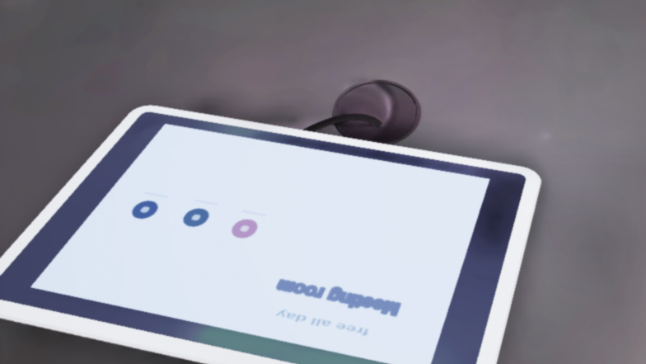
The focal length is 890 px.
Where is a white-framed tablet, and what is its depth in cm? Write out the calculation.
Pixel: (165, 219)
Opposite edges: (55, 196), (512, 298)
Span in the image = sqrt((512 - 55)^2 + (298 - 196)^2) = 468 px
Real span ≈ 26.6 cm
Depth = focal length * real span / span in the image = 890 * 26.6 / 468 = 50.6 cm
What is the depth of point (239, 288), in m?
0.46
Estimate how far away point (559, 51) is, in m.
0.63
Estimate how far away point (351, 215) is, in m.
0.50
